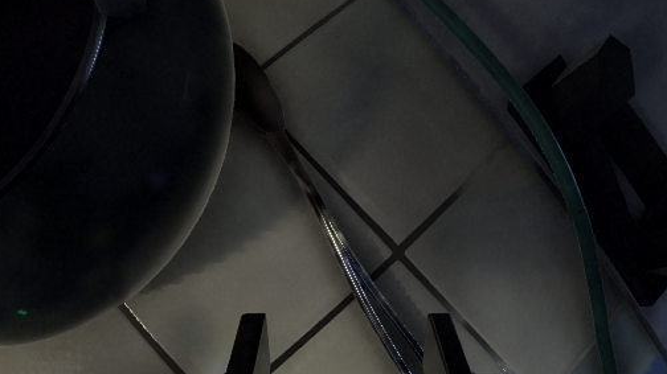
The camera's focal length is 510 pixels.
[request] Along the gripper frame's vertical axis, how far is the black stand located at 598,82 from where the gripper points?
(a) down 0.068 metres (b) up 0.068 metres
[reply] b
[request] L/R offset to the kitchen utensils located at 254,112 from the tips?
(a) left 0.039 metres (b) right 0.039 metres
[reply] a
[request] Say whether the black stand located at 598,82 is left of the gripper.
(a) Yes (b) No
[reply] b
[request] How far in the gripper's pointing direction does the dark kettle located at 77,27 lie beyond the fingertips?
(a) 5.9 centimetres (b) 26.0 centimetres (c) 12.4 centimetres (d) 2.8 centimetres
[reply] c
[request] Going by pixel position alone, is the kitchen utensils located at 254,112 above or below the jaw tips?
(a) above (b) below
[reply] a
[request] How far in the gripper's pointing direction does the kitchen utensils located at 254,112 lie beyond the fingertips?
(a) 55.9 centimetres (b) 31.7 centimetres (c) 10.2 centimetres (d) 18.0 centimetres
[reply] c
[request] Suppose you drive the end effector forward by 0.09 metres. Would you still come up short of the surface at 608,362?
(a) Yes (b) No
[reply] b
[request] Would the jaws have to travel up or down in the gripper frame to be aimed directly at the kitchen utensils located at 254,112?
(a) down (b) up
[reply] b
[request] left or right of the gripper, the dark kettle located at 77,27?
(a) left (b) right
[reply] a
